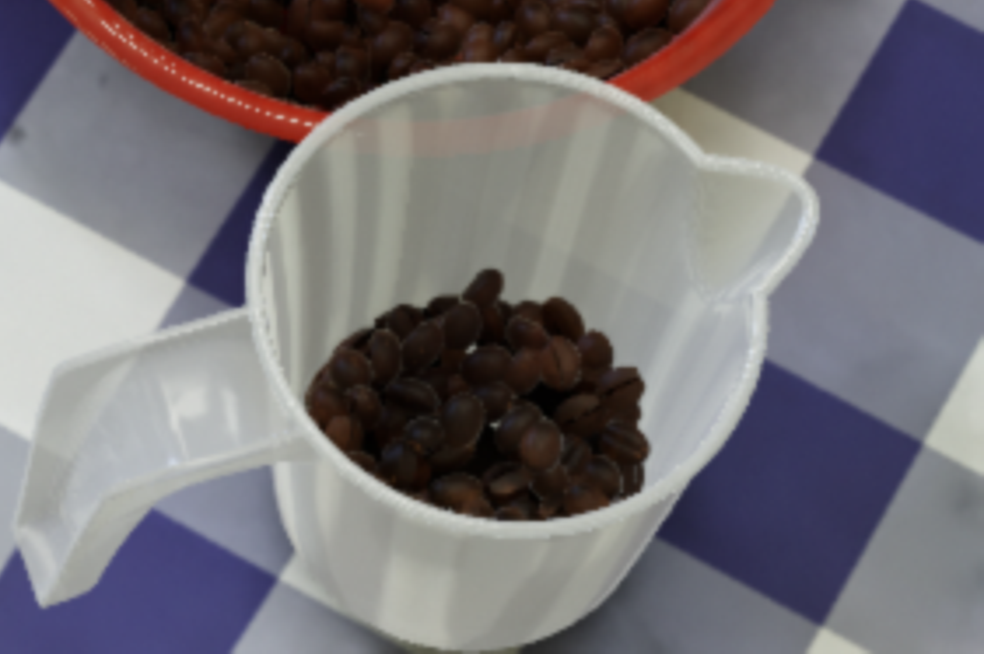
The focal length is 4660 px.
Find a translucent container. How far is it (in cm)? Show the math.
Position in the image: (649, 232)
Opposite edges: (387, 632), (447, 67)
Apparent size = sqrt((447 - 387)**2 + (632 - 67)**2) = 568 px
Real size ~ 10.1 cm
Distance = focal length * real size / apparent size = 4660 * 10.1 / 568 = 82.9 cm
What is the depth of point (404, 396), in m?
0.811
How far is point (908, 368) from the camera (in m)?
0.839
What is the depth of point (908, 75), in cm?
86.7
